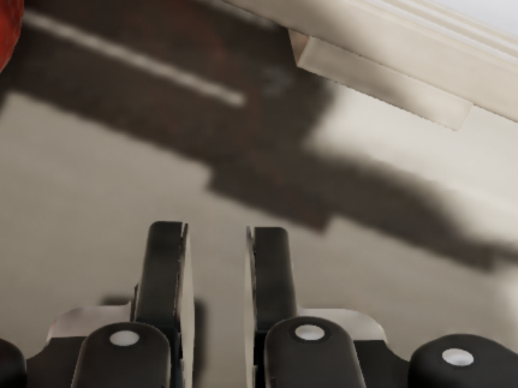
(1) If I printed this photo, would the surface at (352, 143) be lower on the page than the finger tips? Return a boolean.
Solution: False.
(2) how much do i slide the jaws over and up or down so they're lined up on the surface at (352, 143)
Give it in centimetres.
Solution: 3.1 cm to the right and 1.0 cm up.
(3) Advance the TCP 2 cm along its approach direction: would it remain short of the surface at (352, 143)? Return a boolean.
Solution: True
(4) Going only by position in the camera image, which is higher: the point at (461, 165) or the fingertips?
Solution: The point at (461, 165).
